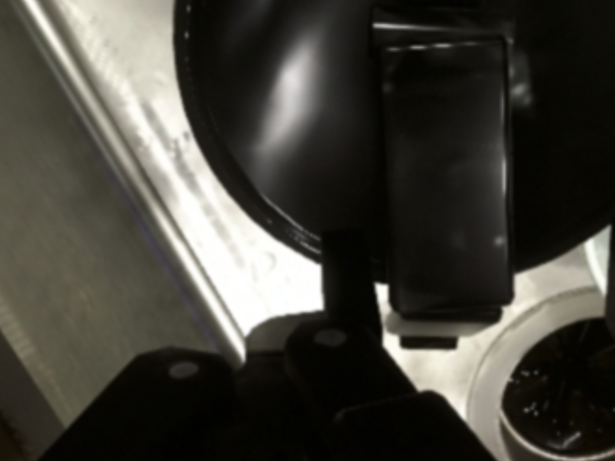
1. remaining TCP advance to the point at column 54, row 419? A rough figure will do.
0.04 m
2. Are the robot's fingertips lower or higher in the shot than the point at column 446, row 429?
higher
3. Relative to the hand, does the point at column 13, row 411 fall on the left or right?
left
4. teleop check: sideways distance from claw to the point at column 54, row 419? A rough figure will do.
left by 0.09 m
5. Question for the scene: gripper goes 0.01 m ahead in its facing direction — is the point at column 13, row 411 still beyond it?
yes
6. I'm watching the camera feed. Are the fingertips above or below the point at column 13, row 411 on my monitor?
above
